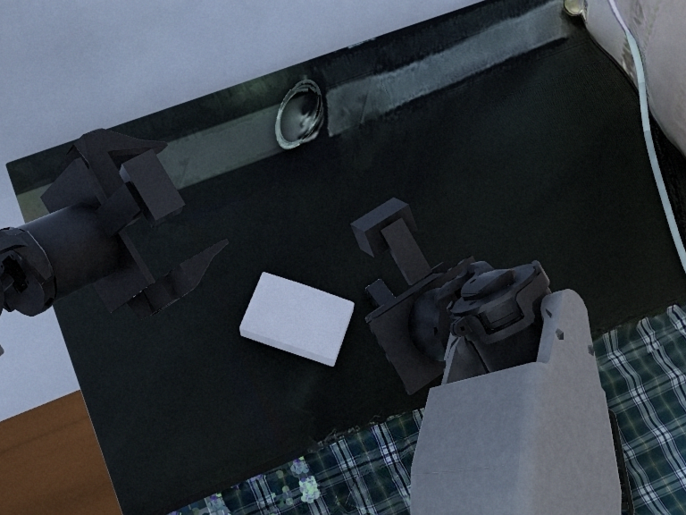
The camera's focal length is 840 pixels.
A straight line from the white block at 312,321 to the coiled ring at 317,92 would be 0.262 m long.
Point 103,278 sits 0.621 m from the camera.
The depth of point 7,299 is 0.582 m.
Point 540,331 lies at a distance from point 307,346 of about 0.279 m.
The depth at the white block at 312,321 is 0.761 m.
Measured from the camera, the coiled ring at 317,92 is 0.885 m away.
